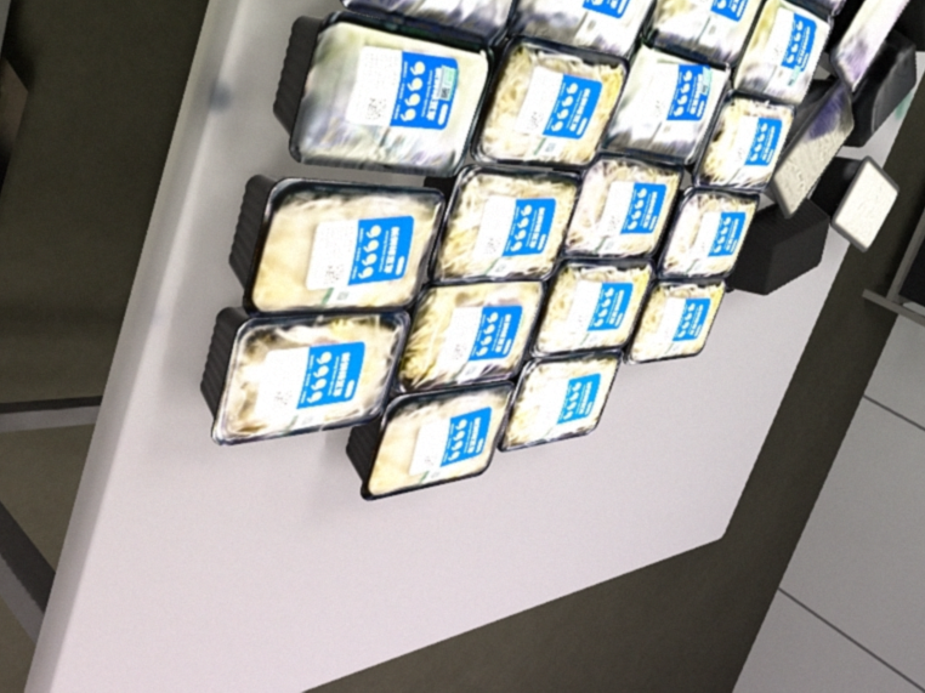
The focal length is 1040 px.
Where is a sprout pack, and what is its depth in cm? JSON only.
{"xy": [318, 376], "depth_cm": 90.6}
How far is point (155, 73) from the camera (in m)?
1.547
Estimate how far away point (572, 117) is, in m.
1.003
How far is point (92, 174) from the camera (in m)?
1.542
